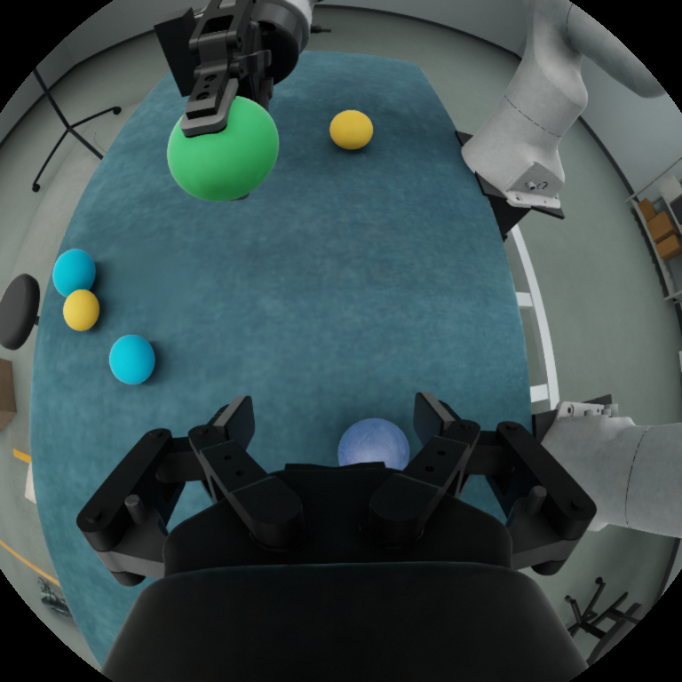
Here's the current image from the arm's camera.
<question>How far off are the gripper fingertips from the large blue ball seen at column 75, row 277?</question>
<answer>~337 mm</answer>
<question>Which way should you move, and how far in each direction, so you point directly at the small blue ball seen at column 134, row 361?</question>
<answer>left by 187 mm; up by 3 mm</answer>
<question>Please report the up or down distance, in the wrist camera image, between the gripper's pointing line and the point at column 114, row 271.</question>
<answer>up by 100 mm</answer>
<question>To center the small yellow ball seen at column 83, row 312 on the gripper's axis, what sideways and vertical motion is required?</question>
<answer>left by 283 mm; up by 53 mm</answer>
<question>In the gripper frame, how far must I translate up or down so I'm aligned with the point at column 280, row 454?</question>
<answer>down by 91 mm</answer>
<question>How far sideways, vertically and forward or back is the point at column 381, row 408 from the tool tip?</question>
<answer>right by 48 mm; down by 54 mm; forward by 115 mm</answer>
